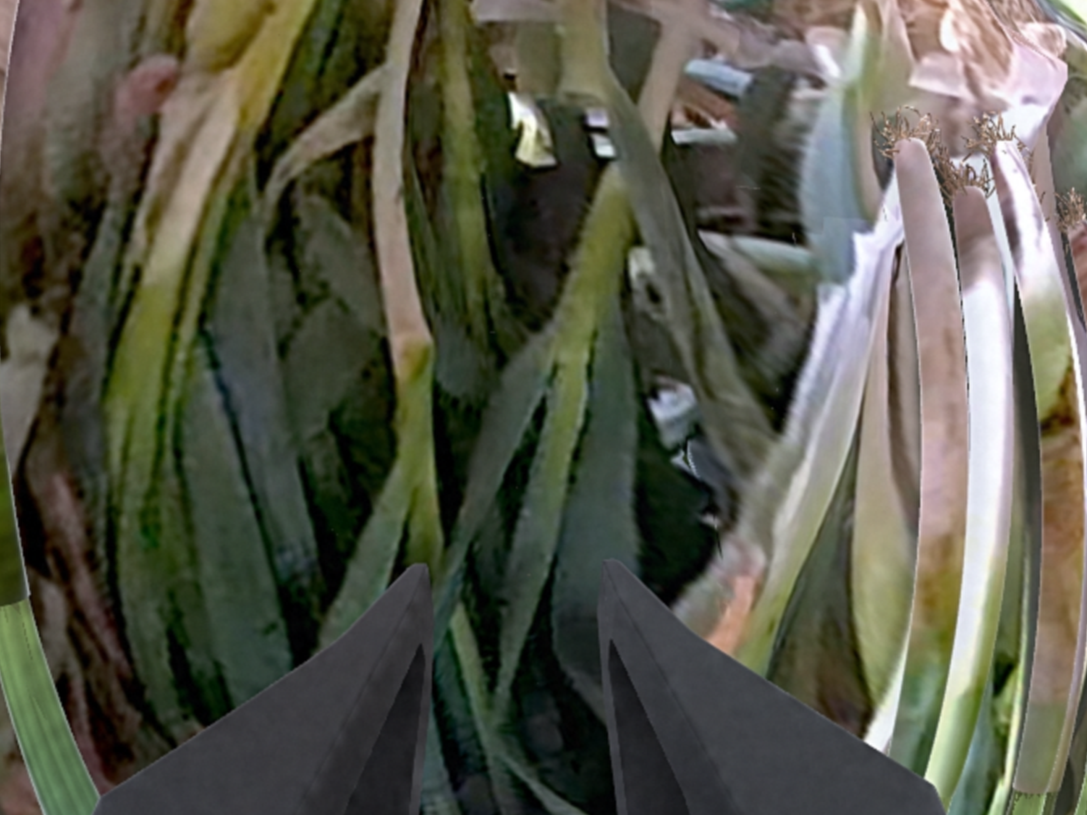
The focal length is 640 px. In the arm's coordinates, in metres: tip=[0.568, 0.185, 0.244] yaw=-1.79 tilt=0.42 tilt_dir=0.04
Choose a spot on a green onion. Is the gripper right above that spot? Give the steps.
Green onion: at (935, 309)
Where the gripper would land: (555, 469)
Gap right in the image ≈ 0.149 m
Gap up in the image ≈ 0.063 m
Image right, in the arm's axes = (cos(yaw), sin(yaw)) = (cos(-1.79), sin(-1.79)) = (-0.217, -0.976)
Image up, in the arm's axes = (-sin(yaw), cos(yaw)) = (0.976, -0.217)
Move = gap right × image right + gap up × image up = 0.149 × (-0.217, -0.976) + 0.063 × (0.976, -0.217) = (0.029, -0.159) m
Goal = tip + move = (0.568, 0.185) + (0.029, -0.159) = (0.597, 0.026) m
Distance to move = √(0.029² + (-0.159)²) = 0.162 m
Lined up (within 0.02 m)? 0.162 ≥ 0.02, so no
